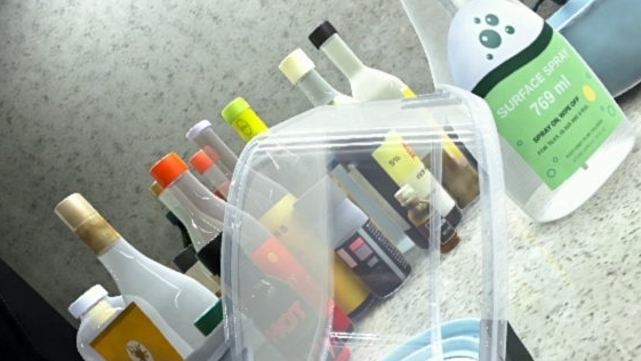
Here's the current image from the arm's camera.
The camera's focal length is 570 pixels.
Prompt: Is the spot at pixel (611, 59) at a shallower depth than the spot at pixel (586, 230)? Return a boolean.
Response: false

Prompt: Which is the closer of the two, the clear spray bottle seen at (469, 43) or the spot at pixel (287, 66)?
Response: the clear spray bottle seen at (469, 43)

Prompt: What margin of depth does the spot at pixel (134, 115) have over the spot at pixel (638, 307)?
Response: 558 mm

Prompt: what is distance of the spot at pixel (254, 70) to the camera
Response: 770 mm

Prompt: How far is the spot at pixel (278, 120) from where the picture was taken?
Response: 773 mm

Prompt: What's the spatial distance between the spot at pixel (254, 70) and the clear spray bottle seen at (469, 43)?
Response: 427 mm

Prompt: How far would I have to move to get from the spot at pixel (586, 230) to the spot at pixel (611, 59) in a straight line?
Response: 220 mm

